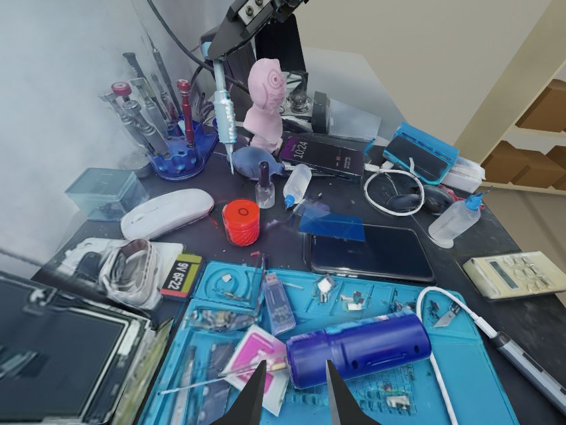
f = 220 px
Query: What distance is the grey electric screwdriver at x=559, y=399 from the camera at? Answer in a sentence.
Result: The camera is separated from the grey electric screwdriver at x=559, y=399 by 16.6 cm.
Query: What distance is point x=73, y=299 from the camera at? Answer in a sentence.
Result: The camera is separated from point x=73, y=299 by 17.4 cm.
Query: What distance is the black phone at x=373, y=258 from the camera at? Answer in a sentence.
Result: The camera is separated from the black phone at x=373, y=258 by 25.8 cm.
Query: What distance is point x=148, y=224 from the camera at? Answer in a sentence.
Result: The camera is separated from point x=148, y=224 by 27.2 cm.
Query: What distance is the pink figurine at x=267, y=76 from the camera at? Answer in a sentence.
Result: The camera is separated from the pink figurine at x=267, y=76 by 34.1 cm.
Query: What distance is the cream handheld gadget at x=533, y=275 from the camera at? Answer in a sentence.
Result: The camera is separated from the cream handheld gadget at x=533, y=275 by 23.5 cm.
